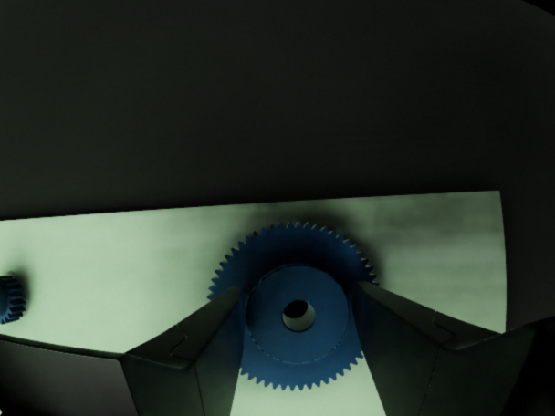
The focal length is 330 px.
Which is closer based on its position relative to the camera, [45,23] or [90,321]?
[90,321]

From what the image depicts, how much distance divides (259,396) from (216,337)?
68mm

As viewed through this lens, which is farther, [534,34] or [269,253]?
[534,34]

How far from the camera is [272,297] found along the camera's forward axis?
0.334 ft

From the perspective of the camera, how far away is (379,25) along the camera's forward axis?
0.481 ft

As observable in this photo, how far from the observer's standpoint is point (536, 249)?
0.135 meters

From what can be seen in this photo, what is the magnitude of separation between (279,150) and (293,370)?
0.087 meters

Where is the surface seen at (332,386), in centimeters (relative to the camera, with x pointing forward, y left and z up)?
(11.7, -2.3, -7.0)

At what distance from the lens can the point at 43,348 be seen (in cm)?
3.0

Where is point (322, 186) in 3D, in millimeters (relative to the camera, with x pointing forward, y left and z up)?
(136, -19, 9)

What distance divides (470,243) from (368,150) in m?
0.060

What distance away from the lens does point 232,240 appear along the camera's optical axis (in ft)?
0.406

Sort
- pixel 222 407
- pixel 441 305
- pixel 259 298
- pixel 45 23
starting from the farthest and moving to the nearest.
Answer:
1. pixel 45 23
2. pixel 441 305
3. pixel 259 298
4. pixel 222 407

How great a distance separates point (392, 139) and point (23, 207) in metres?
0.179

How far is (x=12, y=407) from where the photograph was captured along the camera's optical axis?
3.3 cm

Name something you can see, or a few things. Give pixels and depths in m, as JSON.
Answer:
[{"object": "small blue gear", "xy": [5, 301], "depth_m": 0.106}, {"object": "large blue gear", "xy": [308, 344], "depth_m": 0.100}]

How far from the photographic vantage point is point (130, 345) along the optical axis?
117 mm

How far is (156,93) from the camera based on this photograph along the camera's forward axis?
0.139 m
